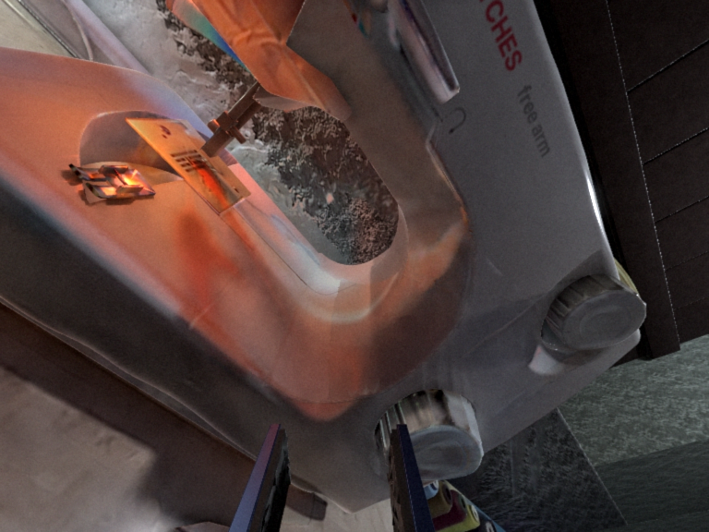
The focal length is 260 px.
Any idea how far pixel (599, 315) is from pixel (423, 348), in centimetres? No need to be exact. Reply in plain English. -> Pixel (423, 348) lies at a distance from pixel (599, 315) of about 10 centimetres.
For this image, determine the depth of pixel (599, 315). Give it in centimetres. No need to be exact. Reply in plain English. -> Relative to the camera, pixel (599, 315) sits at a depth of 15 centimetres.
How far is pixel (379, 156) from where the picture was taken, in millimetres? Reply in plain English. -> From where the picture was taken, pixel (379, 156) is about 135 millimetres away.
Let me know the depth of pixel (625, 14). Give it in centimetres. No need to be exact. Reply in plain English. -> The z-distance from the camera to pixel (625, 14) is 41 centimetres.
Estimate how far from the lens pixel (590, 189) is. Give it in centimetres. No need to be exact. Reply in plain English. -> The camera is separated from pixel (590, 189) by 13 centimetres.
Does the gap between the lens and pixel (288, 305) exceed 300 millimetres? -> No.
